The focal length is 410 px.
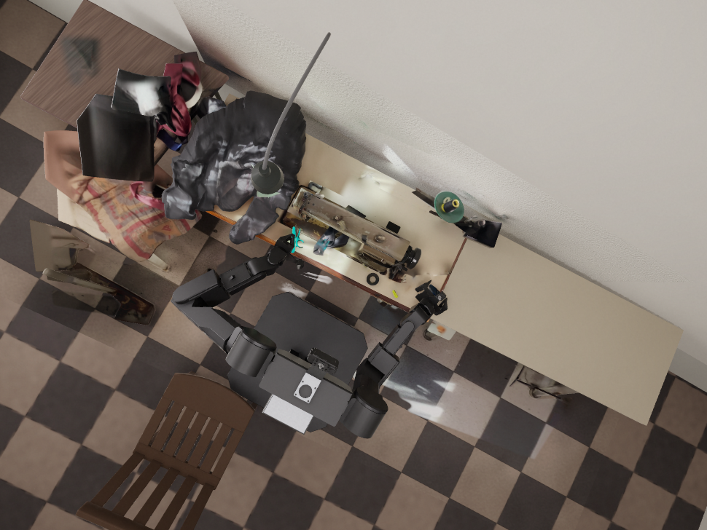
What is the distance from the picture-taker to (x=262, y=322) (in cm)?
223.5

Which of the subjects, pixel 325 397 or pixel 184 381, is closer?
pixel 325 397

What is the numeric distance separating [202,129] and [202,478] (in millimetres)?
1608

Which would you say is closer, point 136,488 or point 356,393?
point 356,393

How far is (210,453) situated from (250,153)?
4.689 feet

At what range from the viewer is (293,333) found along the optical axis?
7.377ft

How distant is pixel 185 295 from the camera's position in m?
1.42

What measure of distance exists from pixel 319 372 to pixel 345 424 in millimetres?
200

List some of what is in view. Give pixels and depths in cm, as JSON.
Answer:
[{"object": "brown chair", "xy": [227, 410], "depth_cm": 200.1}, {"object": "black-and-white curved sheet", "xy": [154, 97], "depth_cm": 156.1}, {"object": "dark fabric strip", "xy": [320, 245], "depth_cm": 172.7}, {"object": "dark curved panel", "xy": [119, 143], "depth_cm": 162.4}, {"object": "green spool disc", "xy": [445, 194], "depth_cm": 169.5}, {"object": "beige sewing machine", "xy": [372, 244], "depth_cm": 152.8}]

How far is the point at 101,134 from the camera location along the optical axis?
1.61 meters

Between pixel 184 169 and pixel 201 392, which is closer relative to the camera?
pixel 184 169

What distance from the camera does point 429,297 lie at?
1.66 m

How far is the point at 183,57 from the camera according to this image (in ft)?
5.47

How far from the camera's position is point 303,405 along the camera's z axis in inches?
48.09

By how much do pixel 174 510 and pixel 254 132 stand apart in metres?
1.62

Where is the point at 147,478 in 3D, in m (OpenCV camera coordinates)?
(-0.917, 0.953, 1.836)

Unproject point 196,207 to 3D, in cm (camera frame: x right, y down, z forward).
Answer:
(-64.0, -23.6, 166.5)

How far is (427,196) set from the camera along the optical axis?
67.50 inches
